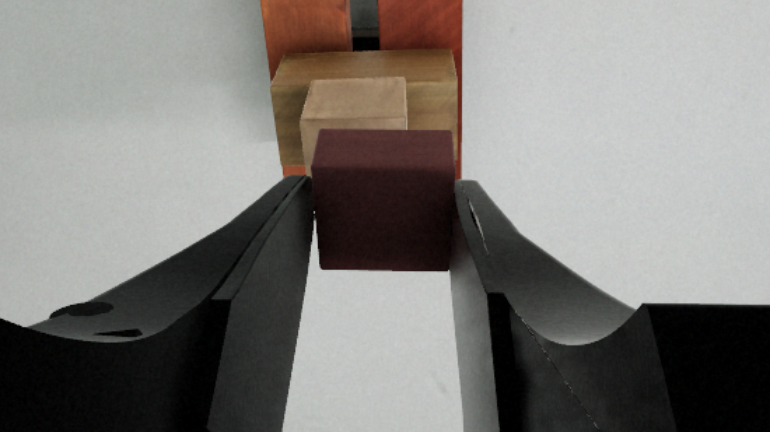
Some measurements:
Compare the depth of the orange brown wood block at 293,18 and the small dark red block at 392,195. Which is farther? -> the orange brown wood block
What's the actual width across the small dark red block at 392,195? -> 29 mm
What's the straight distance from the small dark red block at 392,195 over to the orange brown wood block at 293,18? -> 113 mm
